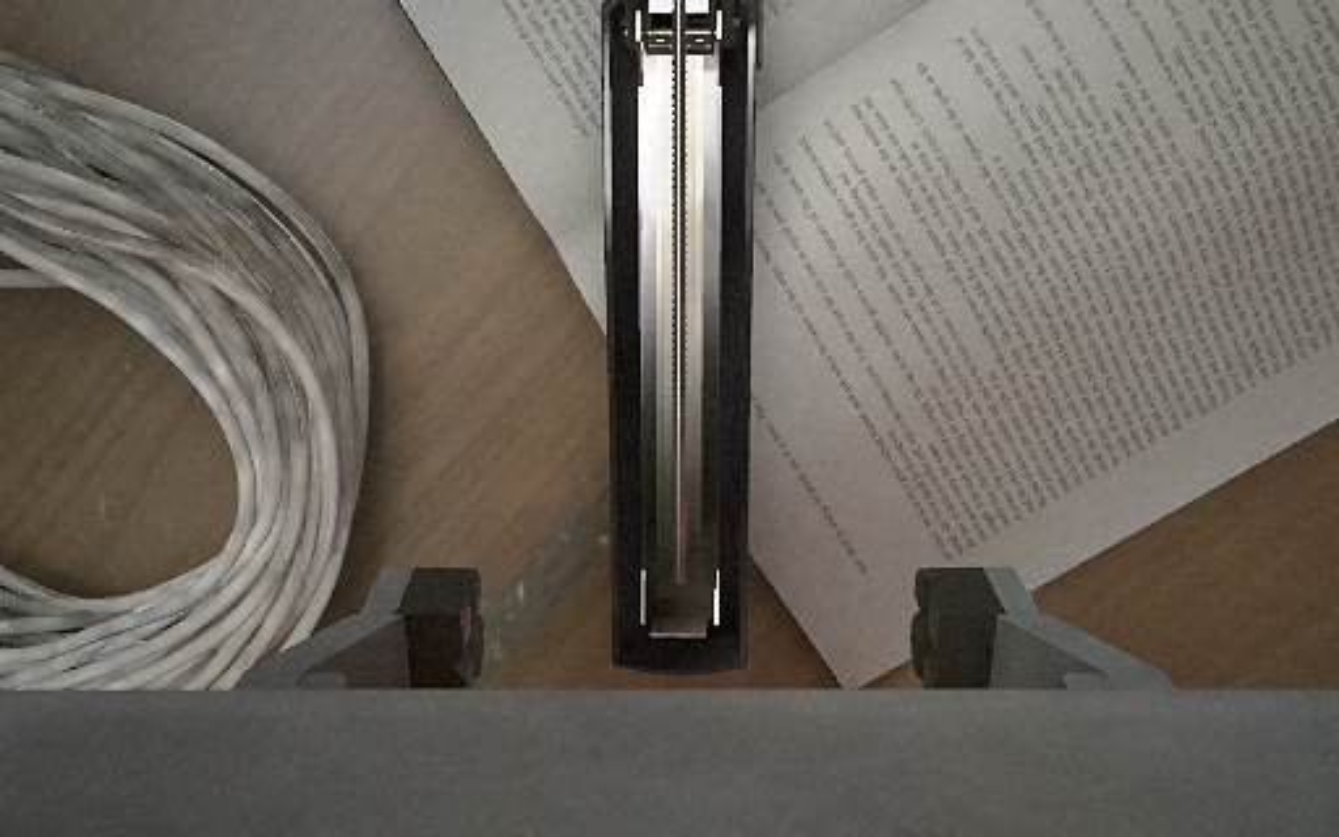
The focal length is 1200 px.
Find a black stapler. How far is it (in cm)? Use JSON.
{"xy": [681, 184], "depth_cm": 25.9}
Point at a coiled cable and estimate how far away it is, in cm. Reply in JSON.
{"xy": [294, 485], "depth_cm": 29.1}
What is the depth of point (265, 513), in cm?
29.1
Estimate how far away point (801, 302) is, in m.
0.286
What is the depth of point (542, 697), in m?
0.138
